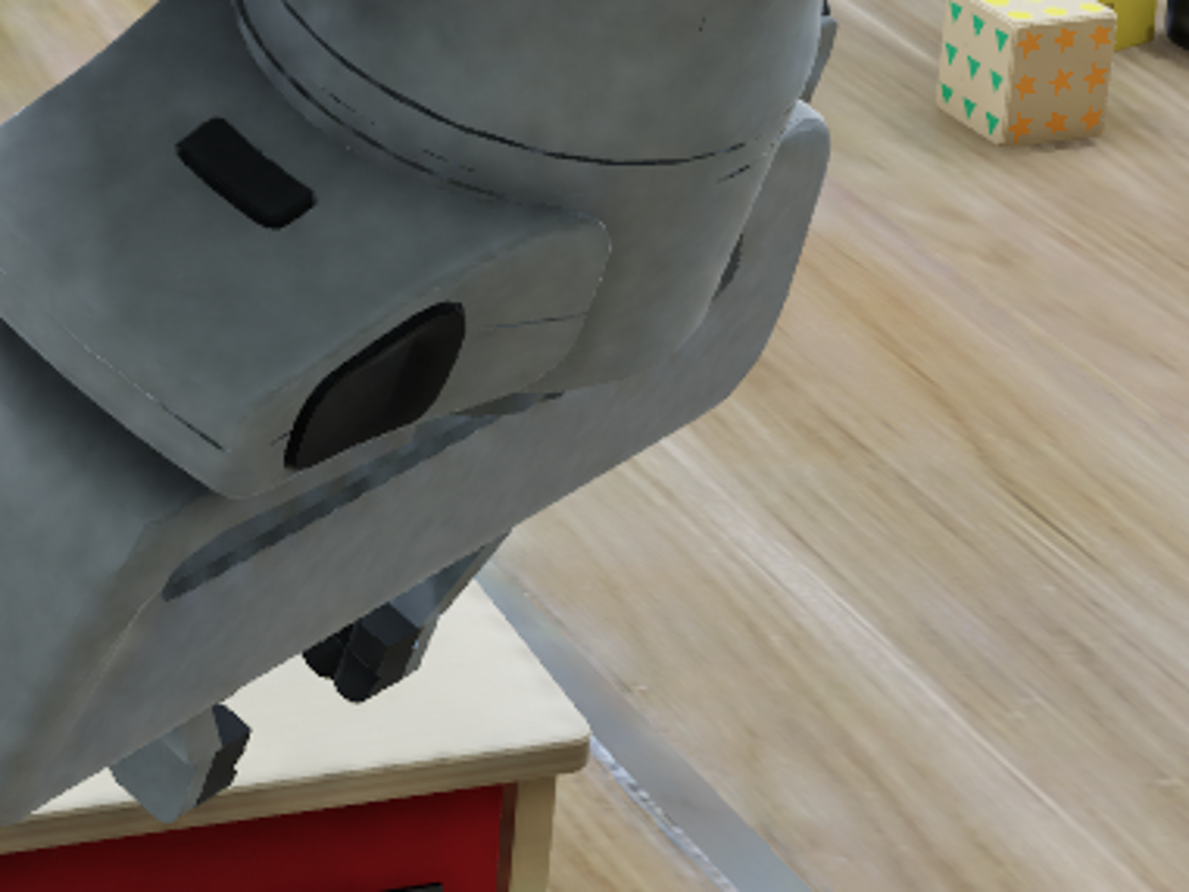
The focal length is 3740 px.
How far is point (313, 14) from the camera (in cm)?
53.4
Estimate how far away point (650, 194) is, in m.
0.541
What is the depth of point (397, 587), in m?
0.623
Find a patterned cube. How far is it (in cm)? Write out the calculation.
Pixel: (1006, 63)
Edges: (942, 52), (1110, 69)
Size in the image = sqrt((1110 - 942)^2 + (69 - 52)^2) = 169 px
True size: about 7.3 cm
Distance from the camera = focal length * true size / size in the image = 3740 * 7.3 / 169 = 161.6 cm
